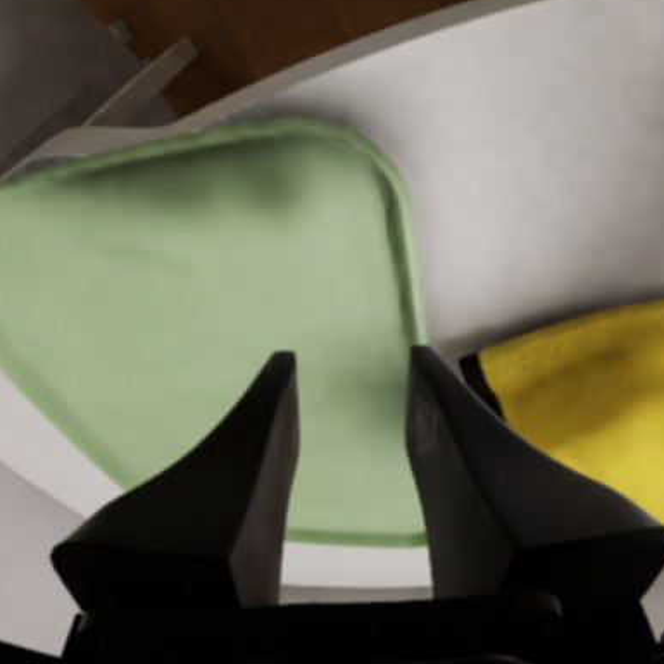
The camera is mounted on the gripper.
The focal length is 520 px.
What left/right and up/down correction puts pixel 659,52 dead ahead of the jaws?
Answer: 9.3 centimeters to the right, 8.3 centimeters up
What advance is still needed to bring the fingertips level with pixel 659,52?
Answer: 4.3 centimeters
Work out how far left or right pixel 61,411 is from the claw.
Answer: 19.9 centimeters to the left
distance from fingertips to pixel 338,385?
Answer: 13.7 centimeters
would 40 centimeters of forward travel leave the gripper short of pixel 61,411
(yes/no)
Answer: No
